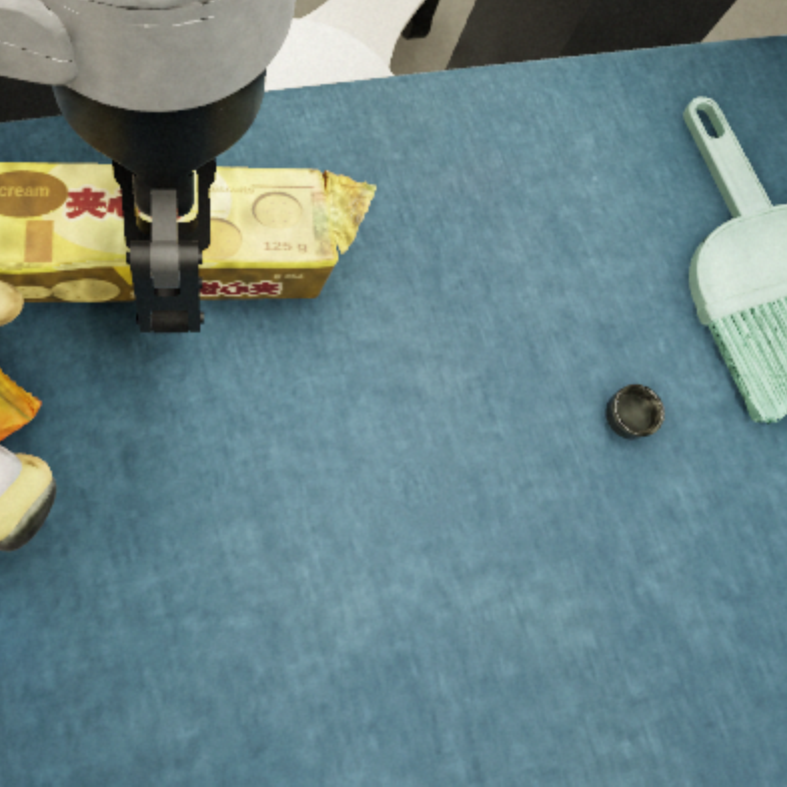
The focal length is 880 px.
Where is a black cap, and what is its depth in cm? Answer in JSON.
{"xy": [641, 407], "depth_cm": 45.9}
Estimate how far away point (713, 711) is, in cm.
42.3
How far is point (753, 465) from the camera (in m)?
0.463
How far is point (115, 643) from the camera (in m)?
0.392
